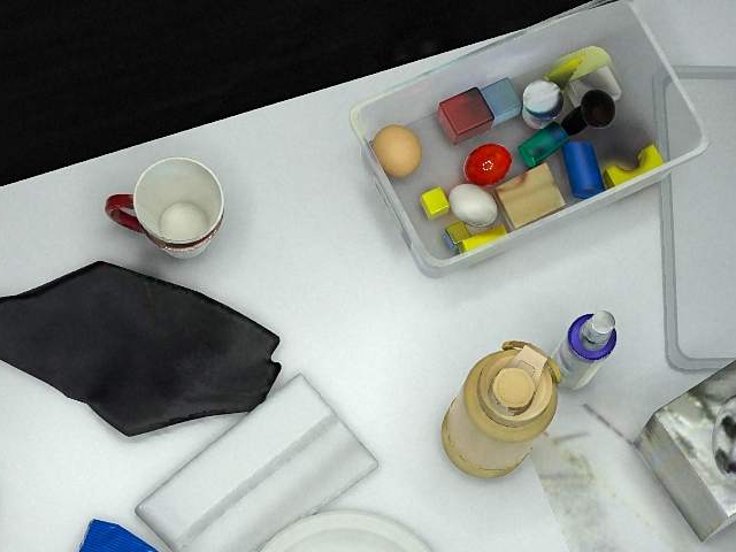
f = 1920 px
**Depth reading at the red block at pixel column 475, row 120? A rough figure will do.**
208 cm

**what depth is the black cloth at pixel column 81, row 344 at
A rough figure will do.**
200 cm

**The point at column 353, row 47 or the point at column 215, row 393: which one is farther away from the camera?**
The point at column 353, row 47

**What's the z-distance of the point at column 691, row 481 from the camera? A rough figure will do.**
191 cm

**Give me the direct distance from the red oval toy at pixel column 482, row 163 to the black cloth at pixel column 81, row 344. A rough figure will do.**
47 cm

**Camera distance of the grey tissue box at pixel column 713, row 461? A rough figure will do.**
189 cm

